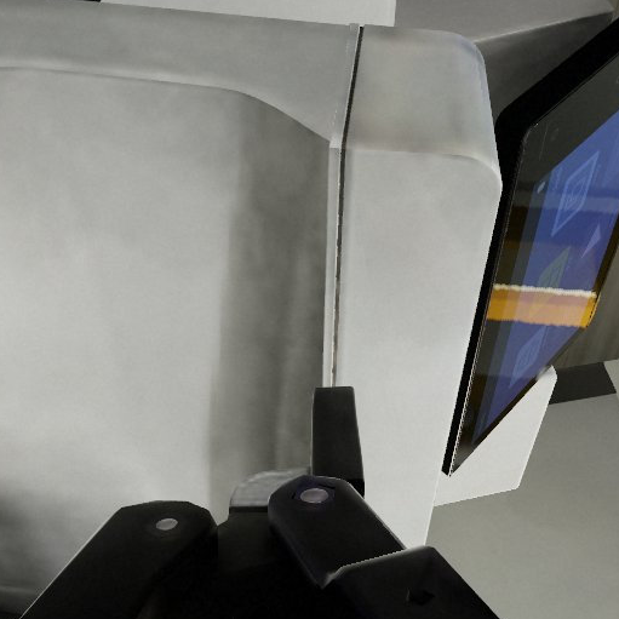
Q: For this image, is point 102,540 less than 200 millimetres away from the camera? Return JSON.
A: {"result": true}
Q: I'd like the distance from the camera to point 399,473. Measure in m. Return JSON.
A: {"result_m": 0.249}
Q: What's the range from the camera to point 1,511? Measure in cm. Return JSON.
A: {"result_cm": 36.7}
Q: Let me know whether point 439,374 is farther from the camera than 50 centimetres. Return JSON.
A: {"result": false}
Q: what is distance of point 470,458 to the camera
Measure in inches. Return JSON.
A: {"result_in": 27.2}
